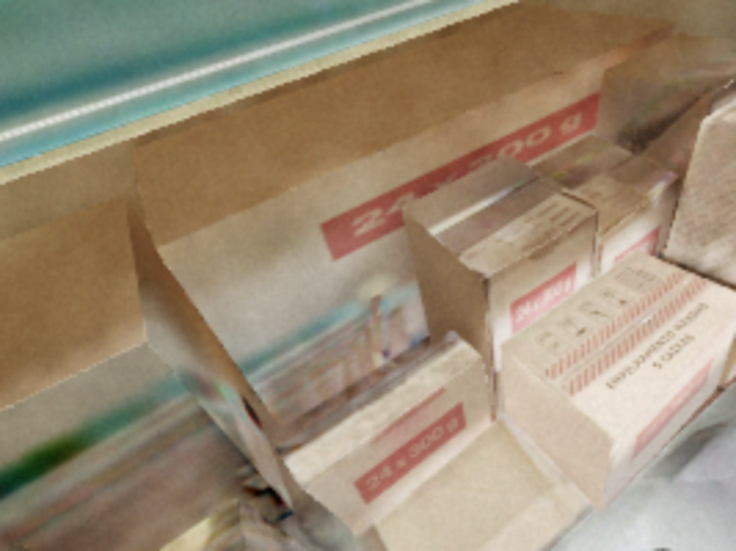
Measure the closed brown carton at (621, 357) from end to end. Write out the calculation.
Real size ≈ 36.1 cm
Endpoints: (535, 444), (701, 278)
Size in pixels = √((701 - 535)² + (444 - 278)²) = 235 px
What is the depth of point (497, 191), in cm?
67.1
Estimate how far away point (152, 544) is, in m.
0.673
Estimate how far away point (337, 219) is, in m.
0.650
